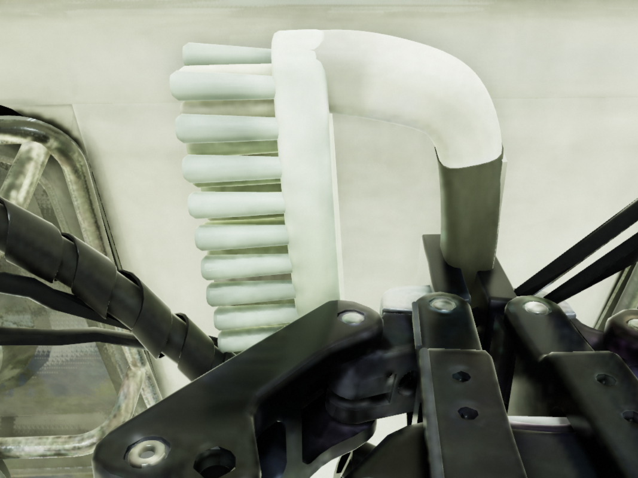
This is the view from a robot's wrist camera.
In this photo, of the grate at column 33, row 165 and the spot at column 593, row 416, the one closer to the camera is the spot at column 593, row 416.
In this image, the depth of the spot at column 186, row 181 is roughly 0.19 m.
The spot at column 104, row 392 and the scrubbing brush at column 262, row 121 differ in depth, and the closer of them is the scrubbing brush at column 262, row 121.
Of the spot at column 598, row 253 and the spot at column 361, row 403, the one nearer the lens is the spot at column 361, row 403.
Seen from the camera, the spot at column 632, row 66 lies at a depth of 0.17 m.
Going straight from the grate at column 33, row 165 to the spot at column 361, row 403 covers 0.10 m.
